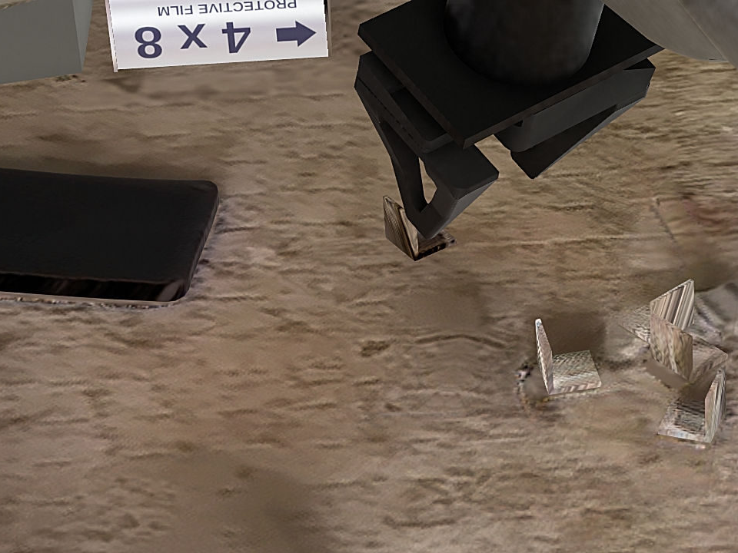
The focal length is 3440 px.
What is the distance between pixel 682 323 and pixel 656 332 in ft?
0.08

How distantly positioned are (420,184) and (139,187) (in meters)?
0.17

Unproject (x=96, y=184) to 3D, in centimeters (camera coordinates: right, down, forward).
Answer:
(-11.6, -3.9, 147.3)

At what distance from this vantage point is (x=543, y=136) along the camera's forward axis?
1.30 meters

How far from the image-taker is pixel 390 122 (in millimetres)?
1303

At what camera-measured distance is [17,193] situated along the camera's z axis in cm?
147.0

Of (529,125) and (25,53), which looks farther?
(25,53)

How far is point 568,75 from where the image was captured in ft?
4.22

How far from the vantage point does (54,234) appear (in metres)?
1.44

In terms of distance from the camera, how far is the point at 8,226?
1451 mm

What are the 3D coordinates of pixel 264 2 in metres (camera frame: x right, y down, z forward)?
(-0.047, -0.123, 1.543)

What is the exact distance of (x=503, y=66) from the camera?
4.180 ft

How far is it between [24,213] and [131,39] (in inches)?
5.14

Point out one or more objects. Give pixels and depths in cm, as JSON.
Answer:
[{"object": "black phone", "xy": [151, 216], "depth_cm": 145.0}, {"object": "small angle bracket", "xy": [685, 355], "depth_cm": 134.3}]

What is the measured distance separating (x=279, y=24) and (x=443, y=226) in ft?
0.77

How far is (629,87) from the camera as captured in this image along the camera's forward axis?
1.32 m

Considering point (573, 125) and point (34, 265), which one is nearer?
point (573, 125)

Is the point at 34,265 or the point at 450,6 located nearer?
the point at 450,6
